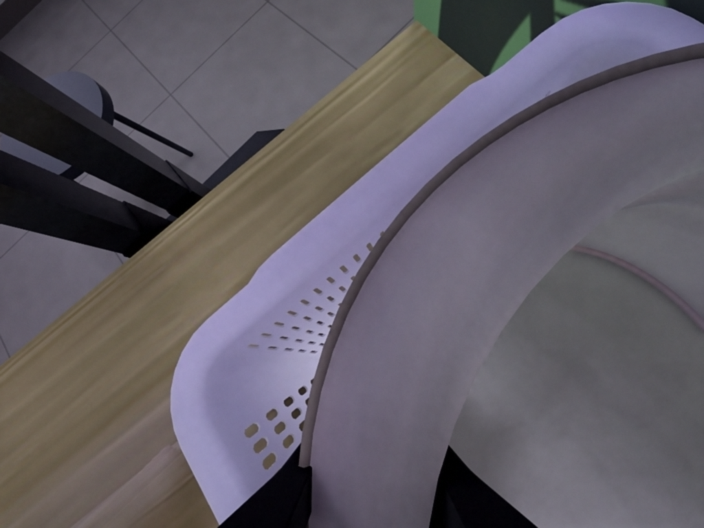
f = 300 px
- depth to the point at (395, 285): 0.068 meters
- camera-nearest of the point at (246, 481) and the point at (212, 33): The point at (246, 481)
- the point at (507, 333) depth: 0.161 meters
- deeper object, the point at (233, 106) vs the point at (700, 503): The point at (233, 106)
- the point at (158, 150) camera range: 1.264 meters
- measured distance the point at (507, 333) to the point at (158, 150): 1.525 meters
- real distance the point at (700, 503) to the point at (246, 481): 0.197 meters
